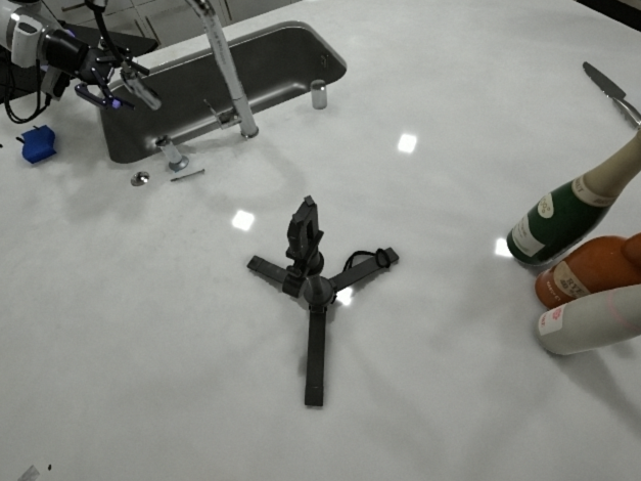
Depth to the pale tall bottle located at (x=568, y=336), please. Approx. 44.5 cm
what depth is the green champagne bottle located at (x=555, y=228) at Approx. 47.4 cm
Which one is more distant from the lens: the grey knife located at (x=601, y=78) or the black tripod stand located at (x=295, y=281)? The grey knife
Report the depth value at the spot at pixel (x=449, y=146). Approx. 73.1 cm
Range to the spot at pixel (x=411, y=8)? Approx. 103.5 cm
